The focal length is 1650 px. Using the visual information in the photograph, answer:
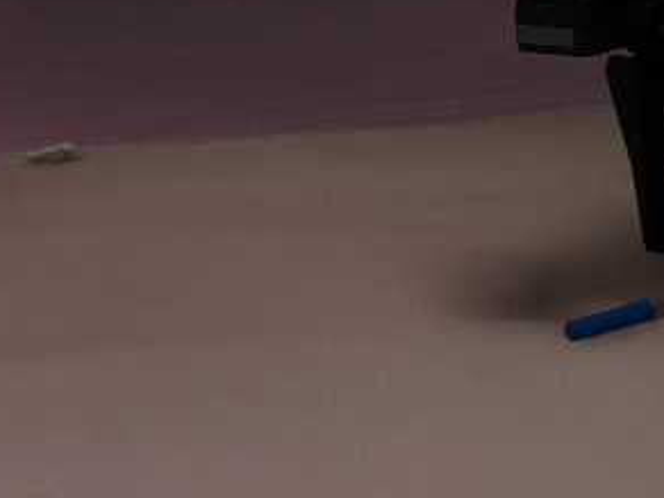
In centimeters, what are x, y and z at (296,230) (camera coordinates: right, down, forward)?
(-1.7, -0.9, 82.5)

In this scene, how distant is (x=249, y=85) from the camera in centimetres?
134.0

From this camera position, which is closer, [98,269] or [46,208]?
[98,269]

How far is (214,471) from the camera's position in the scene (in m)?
0.512

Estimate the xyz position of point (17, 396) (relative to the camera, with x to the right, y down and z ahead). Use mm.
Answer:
(-111, 53, 597)

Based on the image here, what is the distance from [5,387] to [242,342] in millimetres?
91

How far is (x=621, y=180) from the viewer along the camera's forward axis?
0.892m

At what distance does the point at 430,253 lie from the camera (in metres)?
0.763

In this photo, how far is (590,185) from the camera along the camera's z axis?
2.904ft

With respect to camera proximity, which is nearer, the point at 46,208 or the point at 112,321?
the point at 112,321

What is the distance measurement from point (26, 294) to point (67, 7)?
1.383 meters

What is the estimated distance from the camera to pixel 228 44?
1.617m

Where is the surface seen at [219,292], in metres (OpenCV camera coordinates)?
(-0.048, 0.019, 0.718)

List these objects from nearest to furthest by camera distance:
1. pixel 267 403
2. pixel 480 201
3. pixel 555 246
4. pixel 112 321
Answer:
pixel 267 403 < pixel 112 321 < pixel 555 246 < pixel 480 201

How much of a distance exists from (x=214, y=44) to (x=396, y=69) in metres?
0.295

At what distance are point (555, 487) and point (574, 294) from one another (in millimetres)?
209

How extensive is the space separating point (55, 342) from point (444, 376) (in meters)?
0.166

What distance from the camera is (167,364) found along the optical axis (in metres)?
0.622

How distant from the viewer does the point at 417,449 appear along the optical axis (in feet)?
1.701

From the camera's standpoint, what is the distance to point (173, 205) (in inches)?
35.37

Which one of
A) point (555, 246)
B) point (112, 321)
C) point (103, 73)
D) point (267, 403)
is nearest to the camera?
point (267, 403)

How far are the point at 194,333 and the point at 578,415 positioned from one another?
0.184 meters
